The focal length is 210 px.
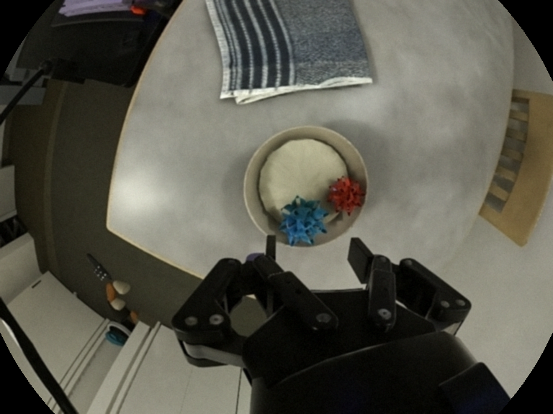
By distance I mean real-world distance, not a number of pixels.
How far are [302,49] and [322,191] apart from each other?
0.681 feet

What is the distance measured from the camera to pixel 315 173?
26.3 cm

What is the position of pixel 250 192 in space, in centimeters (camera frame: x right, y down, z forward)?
(-3.2, -1.8, 25.9)

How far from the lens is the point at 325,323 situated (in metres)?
0.064

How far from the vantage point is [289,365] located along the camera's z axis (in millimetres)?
53

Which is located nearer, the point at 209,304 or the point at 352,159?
the point at 209,304

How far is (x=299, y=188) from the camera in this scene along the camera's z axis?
0.268m

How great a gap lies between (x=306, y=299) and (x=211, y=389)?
5.708 feet

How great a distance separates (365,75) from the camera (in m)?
0.238

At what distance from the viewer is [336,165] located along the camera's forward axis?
261 mm

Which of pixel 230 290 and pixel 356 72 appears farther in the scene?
pixel 356 72

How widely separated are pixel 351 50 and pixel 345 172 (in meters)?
0.185

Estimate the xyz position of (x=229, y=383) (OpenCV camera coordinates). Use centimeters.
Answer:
(-37.2, 139.3, 120.6)

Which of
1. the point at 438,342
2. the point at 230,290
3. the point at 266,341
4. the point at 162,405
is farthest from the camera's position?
the point at 162,405

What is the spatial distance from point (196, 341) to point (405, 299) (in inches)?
4.78

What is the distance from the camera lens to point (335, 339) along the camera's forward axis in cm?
6.3

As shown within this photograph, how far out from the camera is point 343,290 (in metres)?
0.097
